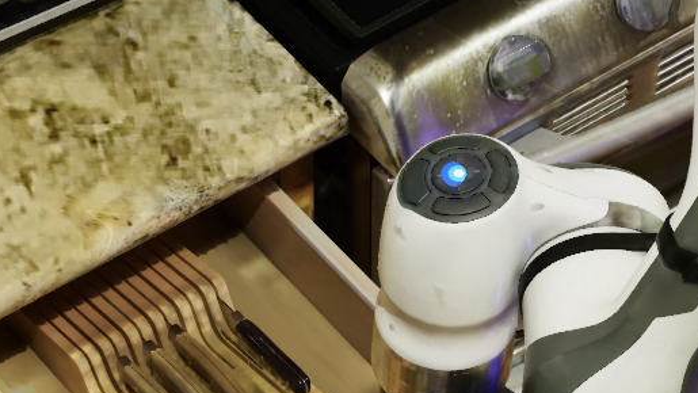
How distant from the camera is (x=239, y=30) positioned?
2.260 metres

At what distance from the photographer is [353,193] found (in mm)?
2305

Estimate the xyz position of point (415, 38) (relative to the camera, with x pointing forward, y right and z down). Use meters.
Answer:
(2.219, 0.050, -0.119)

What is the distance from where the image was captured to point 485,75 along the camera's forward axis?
222.6 cm

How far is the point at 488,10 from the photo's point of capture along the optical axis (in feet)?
7.349

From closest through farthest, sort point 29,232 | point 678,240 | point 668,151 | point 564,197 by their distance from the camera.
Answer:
point 678,240 → point 564,197 → point 29,232 → point 668,151

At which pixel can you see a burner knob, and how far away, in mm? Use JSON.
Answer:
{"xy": [639, 8], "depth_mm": 2279}

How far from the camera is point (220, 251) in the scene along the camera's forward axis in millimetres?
2318

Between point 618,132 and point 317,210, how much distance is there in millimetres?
258

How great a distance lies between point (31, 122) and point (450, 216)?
0.588 metres

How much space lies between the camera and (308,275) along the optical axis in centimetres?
226.1

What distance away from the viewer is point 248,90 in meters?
2.217

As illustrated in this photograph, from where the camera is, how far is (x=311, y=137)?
2.194m

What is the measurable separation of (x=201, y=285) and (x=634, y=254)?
0.574 m

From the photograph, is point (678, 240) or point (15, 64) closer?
point (678, 240)

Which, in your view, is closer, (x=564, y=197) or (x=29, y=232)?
(x=564, y=197)

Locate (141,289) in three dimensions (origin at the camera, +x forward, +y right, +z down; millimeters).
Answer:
(2223, -157, 70)

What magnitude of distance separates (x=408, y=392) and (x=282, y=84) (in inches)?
18.64

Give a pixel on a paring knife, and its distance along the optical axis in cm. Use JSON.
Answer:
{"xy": [279, 361], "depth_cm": 216.2}
